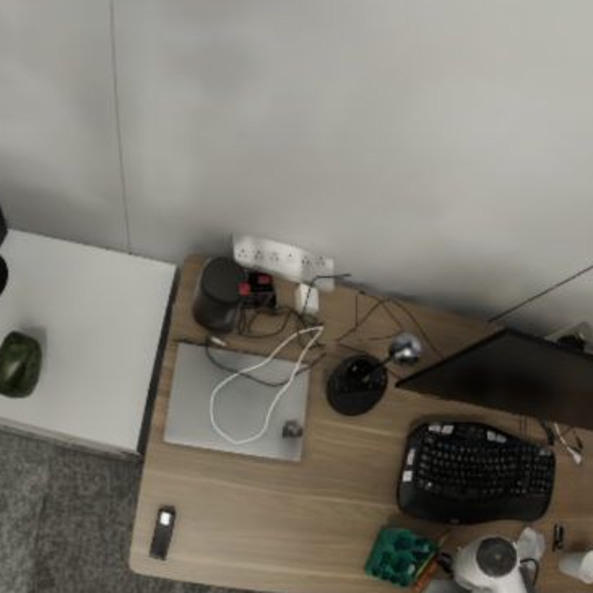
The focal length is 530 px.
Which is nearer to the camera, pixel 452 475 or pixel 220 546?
pixel 220 546

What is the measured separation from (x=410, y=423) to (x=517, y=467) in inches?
12.65

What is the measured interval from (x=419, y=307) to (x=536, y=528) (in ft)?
2.26

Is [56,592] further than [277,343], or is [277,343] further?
[56,592]

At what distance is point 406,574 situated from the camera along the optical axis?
1.05 metres

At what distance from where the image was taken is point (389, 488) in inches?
45.82

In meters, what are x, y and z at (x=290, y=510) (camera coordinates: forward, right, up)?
(1.089, -0.011, -0.471)

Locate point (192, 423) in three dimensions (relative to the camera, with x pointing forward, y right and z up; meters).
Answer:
(1.084, -0.222, -0.270)

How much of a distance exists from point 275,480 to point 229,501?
0.366 ft

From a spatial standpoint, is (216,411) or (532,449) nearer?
(216,411)

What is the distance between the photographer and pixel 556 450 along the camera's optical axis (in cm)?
132.0

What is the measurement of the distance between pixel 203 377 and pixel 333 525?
1.462 ft

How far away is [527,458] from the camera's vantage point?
1227 mm

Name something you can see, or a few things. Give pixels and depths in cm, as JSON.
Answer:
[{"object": "green holder", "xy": [387, 558], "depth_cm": 106.4}, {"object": "silver laptop", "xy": [238, 395], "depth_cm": 112.9}, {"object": "black keyboard", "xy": [457, 458], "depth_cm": 117.9}, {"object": "black monitor", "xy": [536, 363], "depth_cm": 86.5}]

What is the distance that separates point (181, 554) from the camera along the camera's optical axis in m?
1.00

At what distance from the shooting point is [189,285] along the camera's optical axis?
120.5 centimetres

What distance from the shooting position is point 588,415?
112.0 centimetres

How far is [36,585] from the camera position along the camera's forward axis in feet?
4.81
